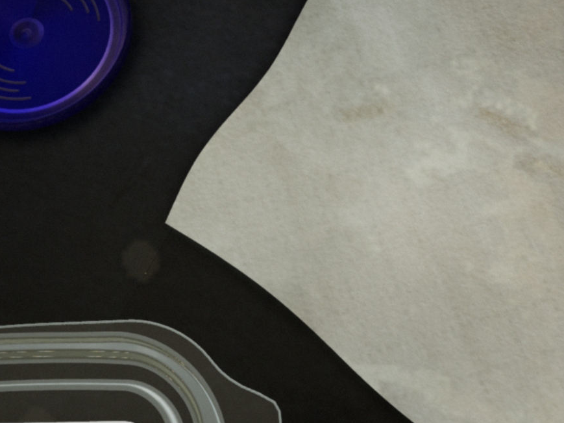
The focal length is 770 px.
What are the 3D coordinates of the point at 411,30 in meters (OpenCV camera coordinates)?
(0.050, -0.069, 0.296)

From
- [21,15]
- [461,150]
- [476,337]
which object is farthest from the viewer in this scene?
[21,15]

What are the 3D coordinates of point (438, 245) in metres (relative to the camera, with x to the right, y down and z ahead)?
(0.054, 0.012, 0.269)

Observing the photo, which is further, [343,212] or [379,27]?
[379,27]

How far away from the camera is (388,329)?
0.260 m

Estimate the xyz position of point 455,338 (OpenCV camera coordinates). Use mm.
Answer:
(58, 42, 259)

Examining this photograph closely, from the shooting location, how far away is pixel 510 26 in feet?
0.964

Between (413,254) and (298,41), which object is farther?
(298,41)

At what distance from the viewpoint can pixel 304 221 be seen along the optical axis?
0.897ft

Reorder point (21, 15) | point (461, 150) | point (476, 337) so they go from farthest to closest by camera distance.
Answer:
1. point (21, 15)
2. point (461, 150)
3. point (476, 337)

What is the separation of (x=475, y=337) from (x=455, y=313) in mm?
10

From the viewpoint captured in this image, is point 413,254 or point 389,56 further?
point 389,56

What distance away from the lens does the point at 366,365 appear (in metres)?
0.257

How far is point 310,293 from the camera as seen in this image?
10.41 inches

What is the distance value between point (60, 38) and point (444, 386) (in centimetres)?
19.3

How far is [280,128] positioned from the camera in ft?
0.932

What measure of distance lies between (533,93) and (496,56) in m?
0.020

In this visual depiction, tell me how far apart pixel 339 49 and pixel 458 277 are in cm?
9.6

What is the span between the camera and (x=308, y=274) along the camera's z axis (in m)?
0.267

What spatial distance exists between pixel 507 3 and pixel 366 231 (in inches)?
4.20

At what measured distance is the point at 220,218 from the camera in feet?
0.901

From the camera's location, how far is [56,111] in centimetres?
29.0
